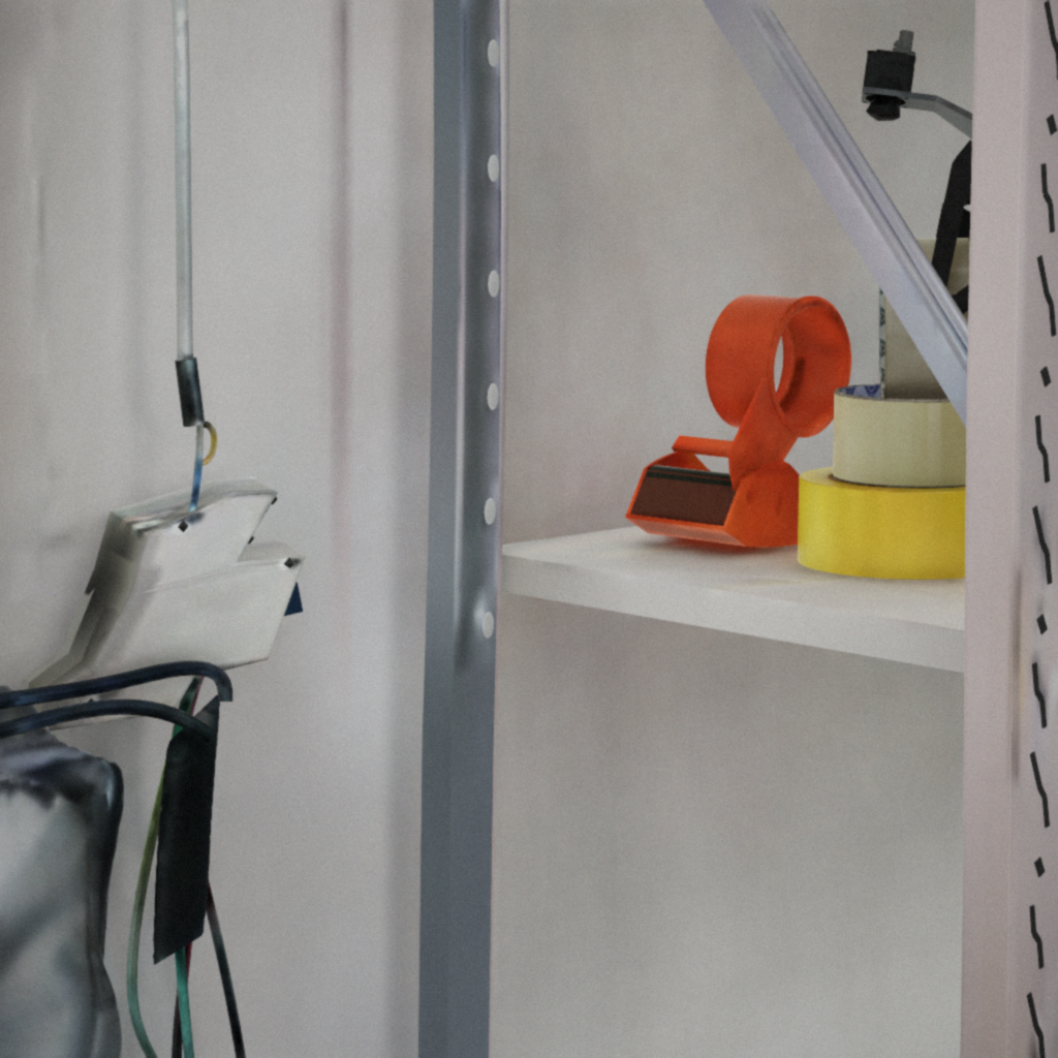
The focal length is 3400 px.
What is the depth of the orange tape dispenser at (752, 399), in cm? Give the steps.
Actual size ≈ 14.0 cm
Edge pixels: (707, 541), (786, 296)
Size in pixels = √((786 - 707)² + (541 - 296)²) = 257 px
Depth = focal length · actual size / size in pixels = 3400 · 14.0 / 257 = 185.2 cm
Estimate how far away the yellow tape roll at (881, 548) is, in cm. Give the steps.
Actual size ≈ 4.7 cm
Edge pixels: (878, 578), (884, 486)
Size in pixels = √((884 - 878)² + (578 - 486)²) = 92 px
Depth = focal length · actual size / size in pixels = 3400 · 4.7 / 92 = 173.7 cm
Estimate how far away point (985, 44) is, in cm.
147.2
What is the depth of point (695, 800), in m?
2.009
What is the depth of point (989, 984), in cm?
152.6
